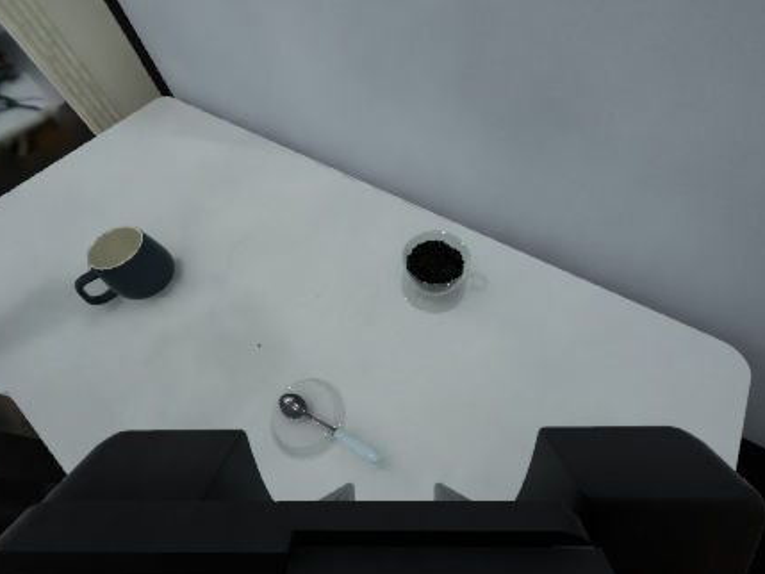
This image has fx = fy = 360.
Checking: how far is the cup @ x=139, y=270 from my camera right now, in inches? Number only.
20.4
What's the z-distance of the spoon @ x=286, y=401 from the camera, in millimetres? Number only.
451
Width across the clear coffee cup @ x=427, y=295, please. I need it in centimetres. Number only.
10.5
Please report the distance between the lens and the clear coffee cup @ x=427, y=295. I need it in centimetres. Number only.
46.8
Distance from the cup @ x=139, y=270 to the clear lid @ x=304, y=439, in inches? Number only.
13.2
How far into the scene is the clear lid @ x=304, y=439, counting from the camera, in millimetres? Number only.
427
